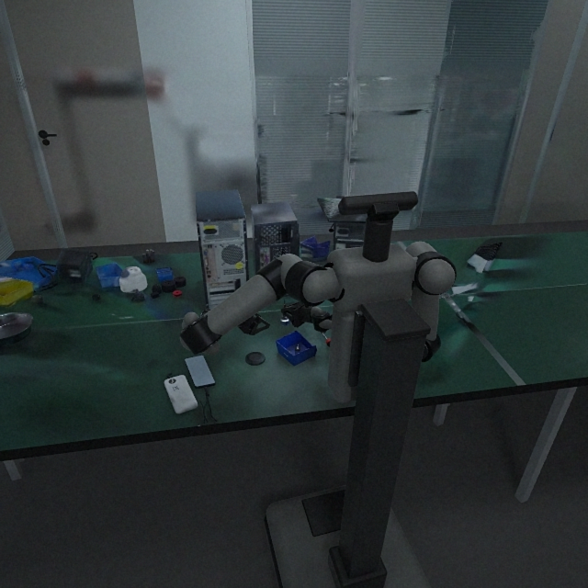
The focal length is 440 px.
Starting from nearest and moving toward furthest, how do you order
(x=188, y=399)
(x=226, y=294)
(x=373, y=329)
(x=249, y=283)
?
(x=373, y=329) < (x=249, y=283) < (x=188, y=399) < (x=226, y=294)

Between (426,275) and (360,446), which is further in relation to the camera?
(360,446)

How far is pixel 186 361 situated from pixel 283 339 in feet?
1.140

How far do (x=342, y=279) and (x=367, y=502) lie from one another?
0.634 metres

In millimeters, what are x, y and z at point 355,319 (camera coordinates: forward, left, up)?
(1039, -143, -59)

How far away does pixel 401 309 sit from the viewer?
99.0 cm

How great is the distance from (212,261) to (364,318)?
2.808ft

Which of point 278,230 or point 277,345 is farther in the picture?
point 278,230

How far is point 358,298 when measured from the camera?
1.026 metres

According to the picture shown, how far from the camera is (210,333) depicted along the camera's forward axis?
102.9cm

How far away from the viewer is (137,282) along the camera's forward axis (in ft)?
6.410

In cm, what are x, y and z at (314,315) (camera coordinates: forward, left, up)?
(146.2, -6.8, -7.1)

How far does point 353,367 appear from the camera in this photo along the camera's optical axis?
1.099 meters

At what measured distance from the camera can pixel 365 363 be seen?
1.036 metres

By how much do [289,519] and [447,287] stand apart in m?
1.128

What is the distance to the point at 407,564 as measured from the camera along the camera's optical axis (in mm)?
1516

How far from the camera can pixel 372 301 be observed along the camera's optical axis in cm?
104.2
